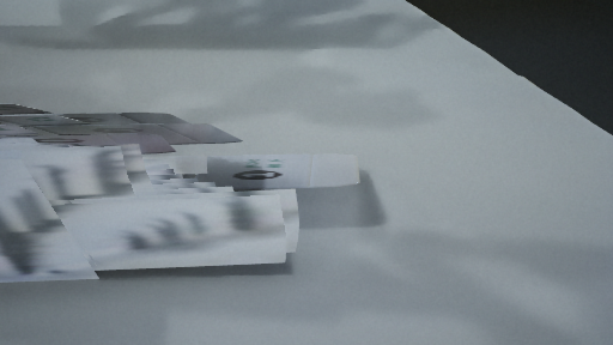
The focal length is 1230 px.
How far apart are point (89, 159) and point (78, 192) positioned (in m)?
0.016

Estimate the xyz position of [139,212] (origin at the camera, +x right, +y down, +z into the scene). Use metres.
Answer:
(-0.030, 0.007, 0.221)

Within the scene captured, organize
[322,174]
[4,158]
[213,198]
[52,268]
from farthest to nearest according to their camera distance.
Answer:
[322,174]
[52,268]
[213,198]
[4,158]

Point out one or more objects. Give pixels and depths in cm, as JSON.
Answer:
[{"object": "white cardboard packaging", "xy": [337, 165], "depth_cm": 30.3}]

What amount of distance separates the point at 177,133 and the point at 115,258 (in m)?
0.047

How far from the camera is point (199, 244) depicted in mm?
243

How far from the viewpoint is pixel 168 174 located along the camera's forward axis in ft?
0.815

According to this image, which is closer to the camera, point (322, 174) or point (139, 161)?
point (139, 161)

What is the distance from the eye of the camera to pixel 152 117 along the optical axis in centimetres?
28.4

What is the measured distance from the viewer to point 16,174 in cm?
19.3

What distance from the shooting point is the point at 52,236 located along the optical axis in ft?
0.743

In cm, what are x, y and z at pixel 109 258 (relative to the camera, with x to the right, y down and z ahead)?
(-4.0, 1.7, 24.9)

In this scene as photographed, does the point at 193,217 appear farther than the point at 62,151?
Yes

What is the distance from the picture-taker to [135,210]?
219 mm

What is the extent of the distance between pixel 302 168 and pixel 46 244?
8.7cm

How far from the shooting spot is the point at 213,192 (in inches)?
8.97

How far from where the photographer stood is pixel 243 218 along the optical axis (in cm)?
22.8

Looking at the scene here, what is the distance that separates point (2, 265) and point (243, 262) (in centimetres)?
4.9
